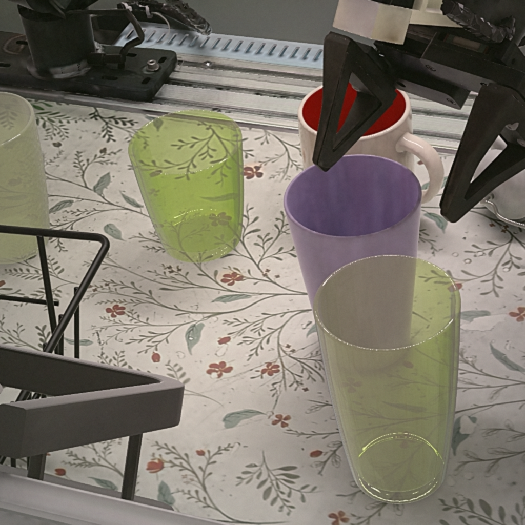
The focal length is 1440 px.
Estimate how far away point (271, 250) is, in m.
1.090
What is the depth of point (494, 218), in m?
1.090
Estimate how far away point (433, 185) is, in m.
1.060
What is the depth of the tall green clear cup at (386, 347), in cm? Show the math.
Real size ≈ 15.4 cm
Edge pixels: (386, 254), (386, 502)
Size in pixels = 502 - 254 = 248 px
Depth = focal length * real size / size in pixels = 1440 * 15.4 / 248 = 89.4 cm
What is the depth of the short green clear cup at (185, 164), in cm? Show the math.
Real size ≈ 11.4 cm
Edge pixels: (183, 110), (191, 262)
Size in pixels = sqrt((191 - 183)^2 + (262 - 110)^2) = 152 px
Depth = focal length * real size / size in pixels = 1440 * 11.4 / 152 = 108.0 cm
